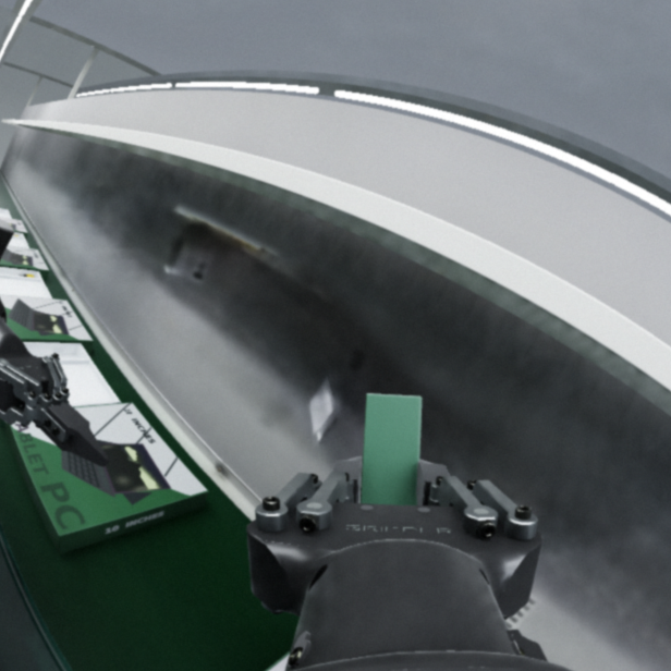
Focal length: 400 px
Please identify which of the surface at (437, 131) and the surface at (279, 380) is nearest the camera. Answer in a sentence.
For the surface at (437, 131) versus the surface at (279, 380), closer to the camera is the surface at (437, 131).
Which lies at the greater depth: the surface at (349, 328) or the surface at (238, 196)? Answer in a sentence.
Out of the surface at (349, 328) and the surface at (238, 196), the one further from the camera is the surface at (238, 196).
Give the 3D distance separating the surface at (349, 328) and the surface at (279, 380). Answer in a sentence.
A string stretched from the surface at (349, 328) to the surface at (279, 380) would measure 0.153 m.
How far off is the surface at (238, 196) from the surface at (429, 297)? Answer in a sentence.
Going straight from the surface at (429, 297) to the surface at (238, 196) covers 0.455 m.
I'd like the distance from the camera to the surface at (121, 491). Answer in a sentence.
The z-distance from the camera to the surface at (121, 491) is 0.502 m.
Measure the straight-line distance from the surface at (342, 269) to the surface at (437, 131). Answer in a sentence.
The direct distance between the surface at (342, 269) and the surface at (437, 131) works out to 0.265 m.
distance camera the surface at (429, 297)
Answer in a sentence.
The range from the camera to the surface at (429, 297) is 0.535 m.
